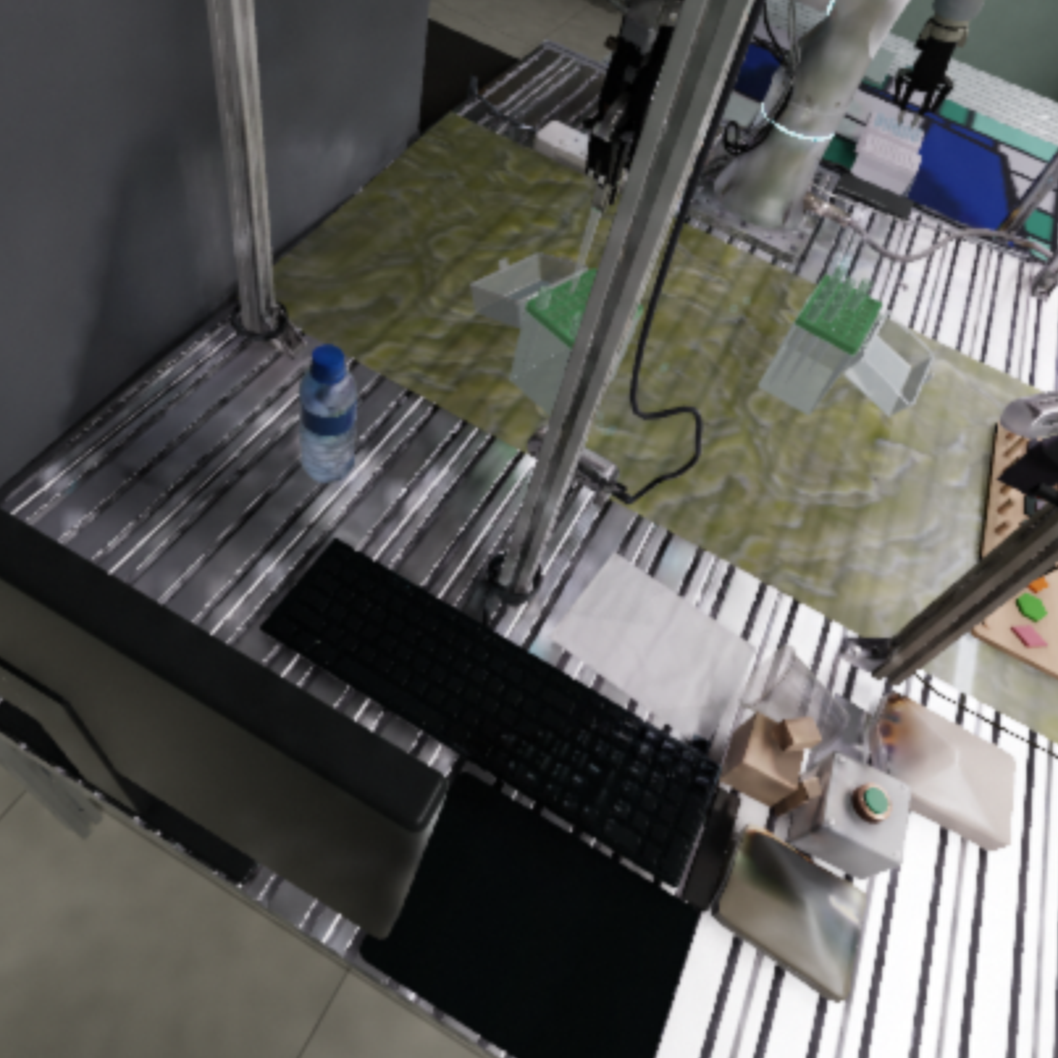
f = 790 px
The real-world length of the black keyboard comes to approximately 43.7 cm.
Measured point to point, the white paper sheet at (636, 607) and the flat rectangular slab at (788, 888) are 29.5 cm apart.
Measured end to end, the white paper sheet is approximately 18.4 cm.
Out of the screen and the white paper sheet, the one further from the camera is the white paper sheet.
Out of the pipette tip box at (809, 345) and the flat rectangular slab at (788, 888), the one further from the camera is the pipette tip box.
